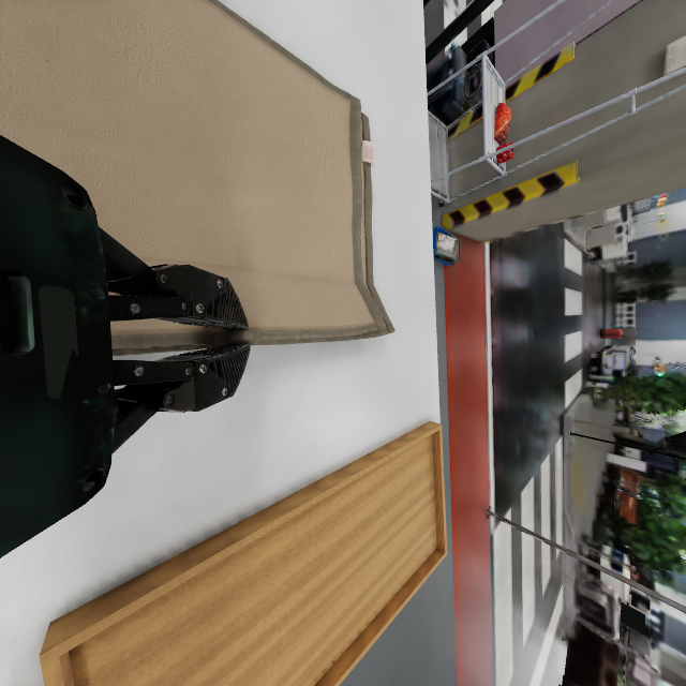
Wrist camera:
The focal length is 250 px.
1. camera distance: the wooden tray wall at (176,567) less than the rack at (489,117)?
yep
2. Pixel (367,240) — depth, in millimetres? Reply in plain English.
The depth is 368 mm.
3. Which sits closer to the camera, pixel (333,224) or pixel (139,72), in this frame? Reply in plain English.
Looks like pixel (139,72).
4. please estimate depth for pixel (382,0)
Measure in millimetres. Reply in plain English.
389 mm.
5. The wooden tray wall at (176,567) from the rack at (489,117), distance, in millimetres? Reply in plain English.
Close to 2148 mm.
